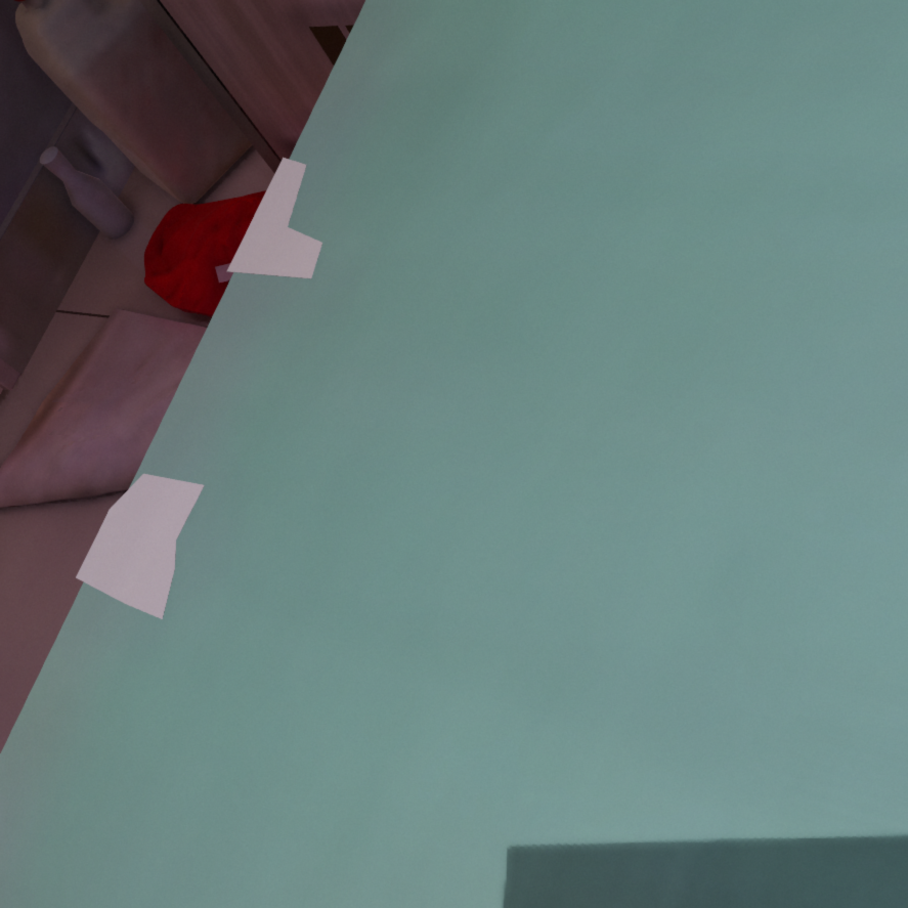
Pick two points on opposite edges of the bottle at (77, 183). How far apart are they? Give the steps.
Real size ≈ 13.1 cm
Edges: (45, 151), (126, 232)
Size in pixels = √((126 - 45)² + (232 - 151)²) = 115 px
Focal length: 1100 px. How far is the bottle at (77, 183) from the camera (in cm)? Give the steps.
Depth = focal length · real size / size in pixels = 1100 · 13.1 / 115 = 125.3 cm
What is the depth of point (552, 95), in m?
0.41
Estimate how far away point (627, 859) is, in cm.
27.9
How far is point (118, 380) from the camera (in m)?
1.24
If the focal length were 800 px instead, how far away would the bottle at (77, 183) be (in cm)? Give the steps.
Depth = focal length · real size / size in pixels = 800 · 13.1 / 115 = 91.1 cm
